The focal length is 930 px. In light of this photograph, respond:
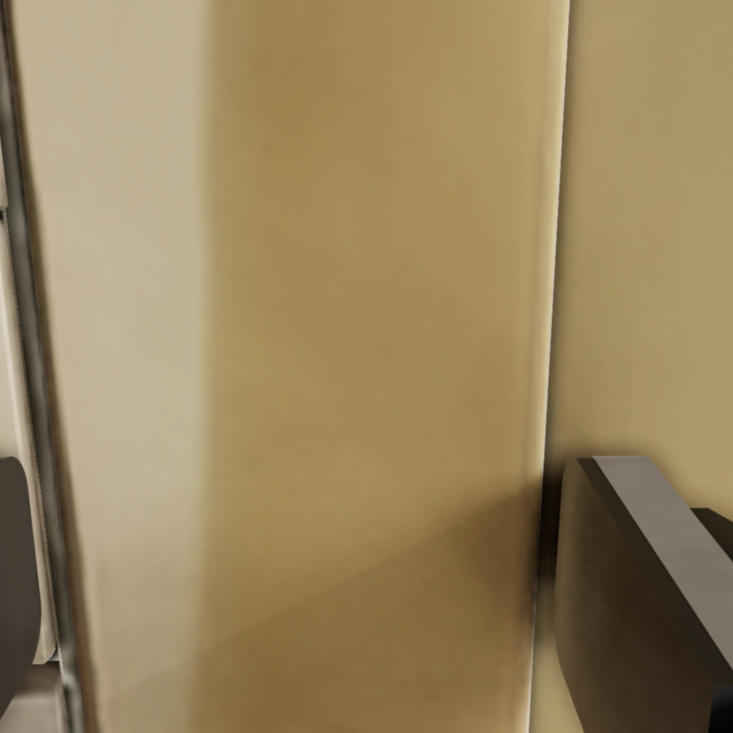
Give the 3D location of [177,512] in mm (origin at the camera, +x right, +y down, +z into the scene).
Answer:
(-19, 14, 92)

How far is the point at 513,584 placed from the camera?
0.088 metres

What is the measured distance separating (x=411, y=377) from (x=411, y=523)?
0.014 metres

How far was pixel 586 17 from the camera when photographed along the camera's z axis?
3.13 inches

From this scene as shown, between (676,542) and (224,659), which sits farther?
(224,659)

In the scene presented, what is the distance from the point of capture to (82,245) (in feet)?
0.278

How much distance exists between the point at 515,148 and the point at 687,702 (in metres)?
0.043

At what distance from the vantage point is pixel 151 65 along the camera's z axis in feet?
0.259

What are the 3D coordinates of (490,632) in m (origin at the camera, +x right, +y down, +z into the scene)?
(0.012, 0.026, 0.090)

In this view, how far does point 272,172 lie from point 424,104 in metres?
0.014

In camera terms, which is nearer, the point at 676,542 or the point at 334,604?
the point at 676,542

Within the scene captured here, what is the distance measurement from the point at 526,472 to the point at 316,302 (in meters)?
0.024

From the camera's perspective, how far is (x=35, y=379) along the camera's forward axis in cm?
9.1

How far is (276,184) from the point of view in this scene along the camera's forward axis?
8.0cm

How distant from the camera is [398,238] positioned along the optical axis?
0.080 m

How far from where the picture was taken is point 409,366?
83 millimetres

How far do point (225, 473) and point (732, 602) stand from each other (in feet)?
0.155

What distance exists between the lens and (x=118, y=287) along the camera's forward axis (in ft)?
0.281

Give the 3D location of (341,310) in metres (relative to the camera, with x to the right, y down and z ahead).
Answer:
(-0.002, -0.005, 0.083)
